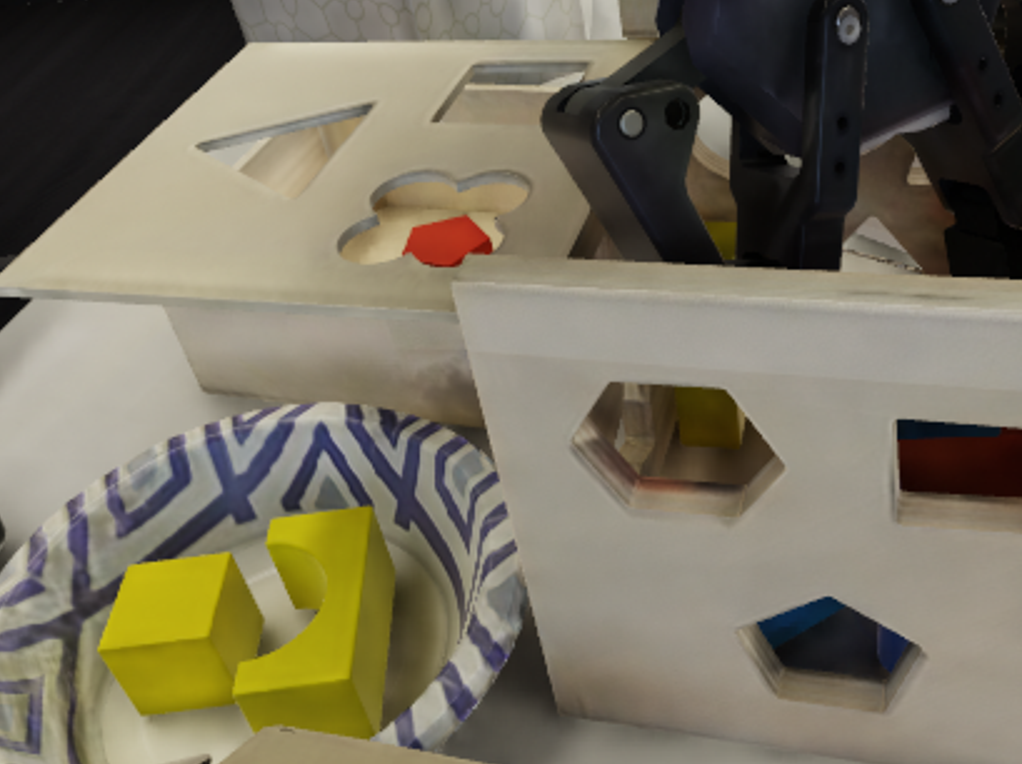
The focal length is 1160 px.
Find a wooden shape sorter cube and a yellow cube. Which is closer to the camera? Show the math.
Wooden shape sorter cube: pixel (638, 528), depth ≈ 24.9 cm
Yellow cube: pixel (201, 605), depth ≈ 30.9 cm
Compare the depths: 24.9 < 30.9
Closer to the camera: wooden shape sorter cube
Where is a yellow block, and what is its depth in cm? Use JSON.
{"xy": [336, 655], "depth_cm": 29.0}
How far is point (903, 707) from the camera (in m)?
0.266
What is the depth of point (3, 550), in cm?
38.3
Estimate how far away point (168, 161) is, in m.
0.298
